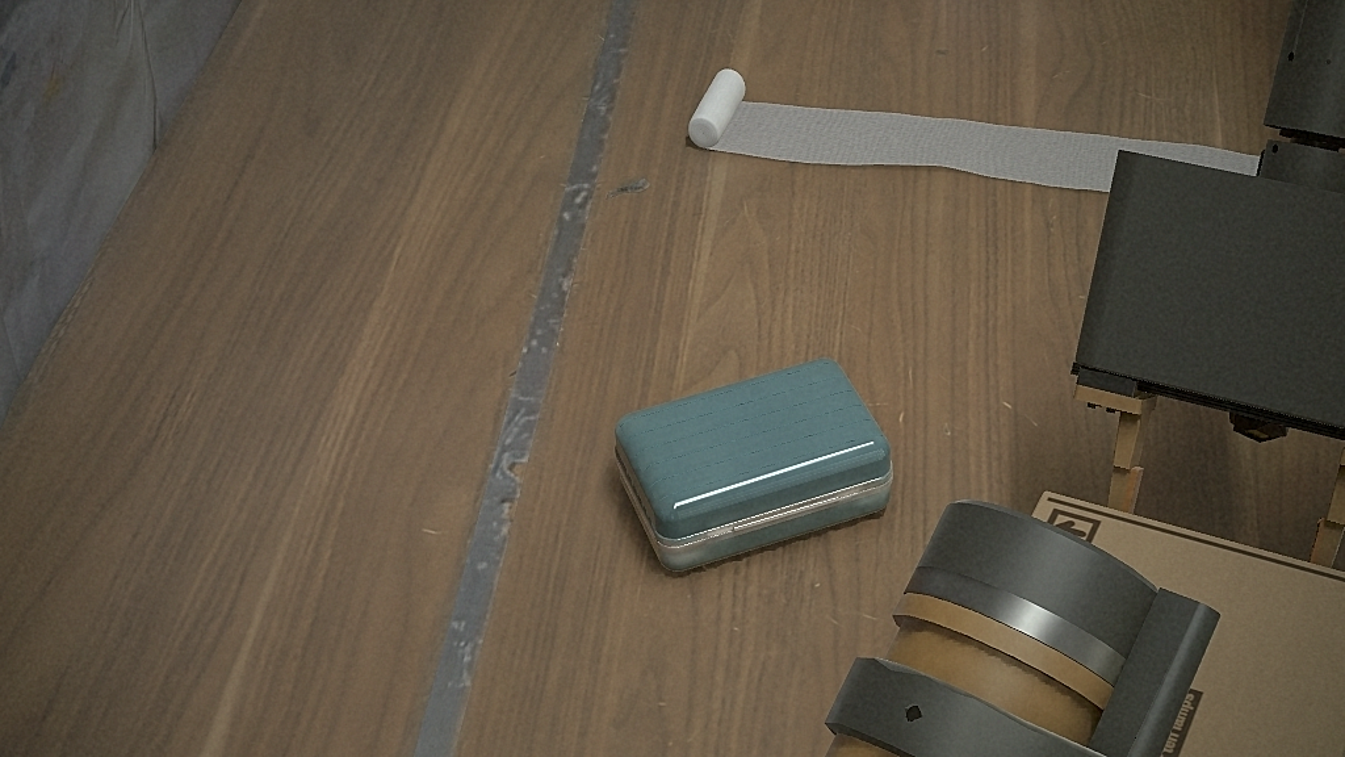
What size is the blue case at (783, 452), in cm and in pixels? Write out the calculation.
Actual size ≈ 12.0 cm
Endpoints: (630, 499), (878, 424)
Size in the image = √((878 − 630)² + (499 − 424)²) = 259 px
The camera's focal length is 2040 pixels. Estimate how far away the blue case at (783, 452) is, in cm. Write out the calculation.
Distance = focal length × actual size ÷ size in the image = 2040 × 12.0 ÷ 259 = 94.5 cm
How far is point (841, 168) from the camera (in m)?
1.175
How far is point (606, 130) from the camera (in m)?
1.221
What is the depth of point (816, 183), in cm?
116.7
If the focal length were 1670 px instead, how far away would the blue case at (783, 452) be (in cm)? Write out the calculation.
Distance = focal length × actual size ÷ size in the image = 1670 × 12.0 ÷ 259 = 77.4 cm
